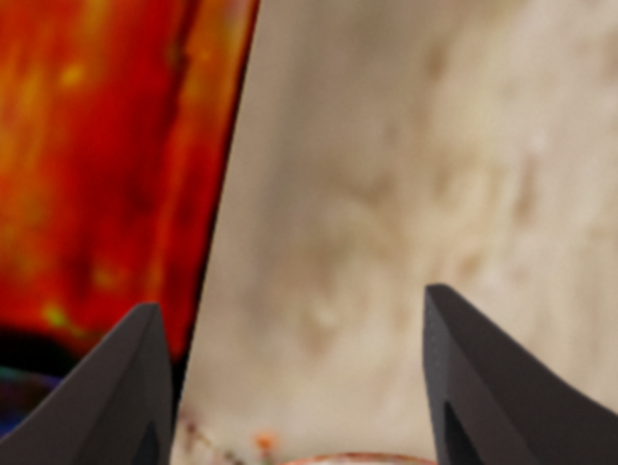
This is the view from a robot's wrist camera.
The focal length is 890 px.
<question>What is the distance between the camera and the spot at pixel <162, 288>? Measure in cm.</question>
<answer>16.5 cm</answer>
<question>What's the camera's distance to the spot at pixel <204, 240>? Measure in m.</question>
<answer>0.161 m</answer>
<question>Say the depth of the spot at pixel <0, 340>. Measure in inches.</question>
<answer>6.7 in</answer>
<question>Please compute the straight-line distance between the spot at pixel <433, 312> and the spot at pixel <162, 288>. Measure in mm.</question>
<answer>71 mm</answer>
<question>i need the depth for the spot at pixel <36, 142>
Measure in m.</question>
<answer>0.153 m</answer>
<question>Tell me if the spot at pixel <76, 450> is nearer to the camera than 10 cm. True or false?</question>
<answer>true</answer>
